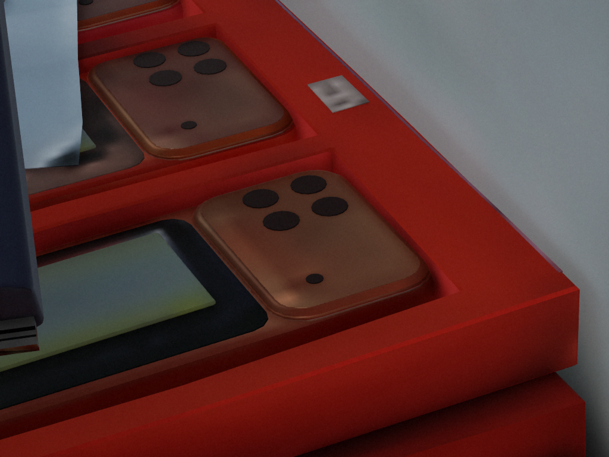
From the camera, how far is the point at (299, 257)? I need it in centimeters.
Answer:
70.9 cm.
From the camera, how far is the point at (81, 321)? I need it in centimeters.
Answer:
69.0 cm.
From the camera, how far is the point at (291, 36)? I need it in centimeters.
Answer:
82.3 cm.
